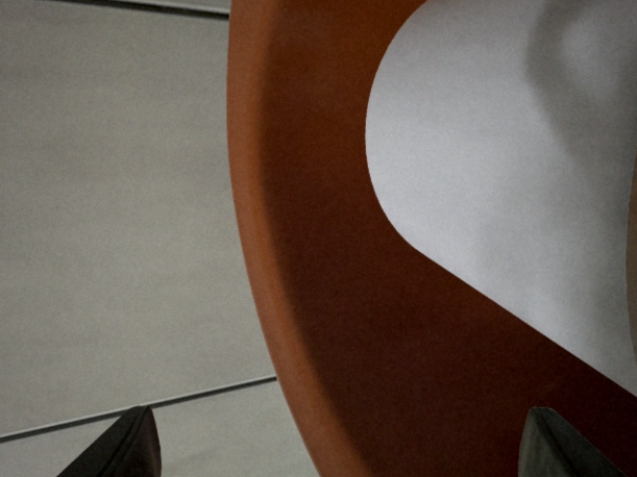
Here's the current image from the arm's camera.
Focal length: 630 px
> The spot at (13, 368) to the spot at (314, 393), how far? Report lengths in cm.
27.3 centimeters
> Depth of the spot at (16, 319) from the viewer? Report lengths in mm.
449 millimeters
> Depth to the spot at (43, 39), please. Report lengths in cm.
40.2 centimeters
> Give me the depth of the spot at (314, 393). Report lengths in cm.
29.8 centimeters
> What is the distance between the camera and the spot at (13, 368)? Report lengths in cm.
45.9 centimeters
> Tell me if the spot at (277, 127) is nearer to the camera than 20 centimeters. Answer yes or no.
no
